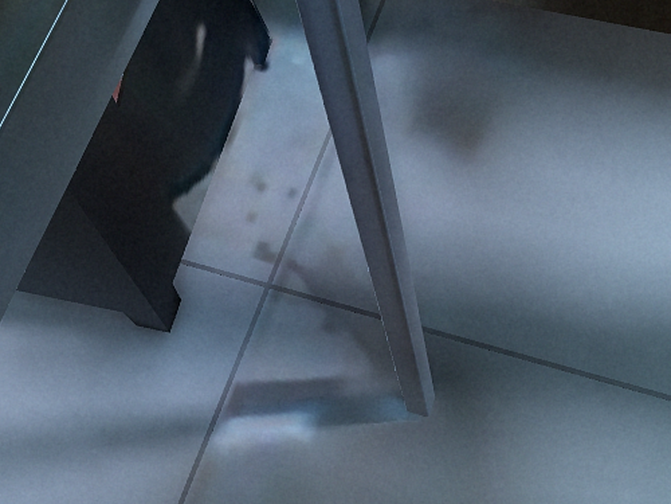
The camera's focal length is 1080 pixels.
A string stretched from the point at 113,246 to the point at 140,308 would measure 10.8 cm.
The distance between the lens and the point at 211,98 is 104.5 cm.
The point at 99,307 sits 102.6 cm from the camera.
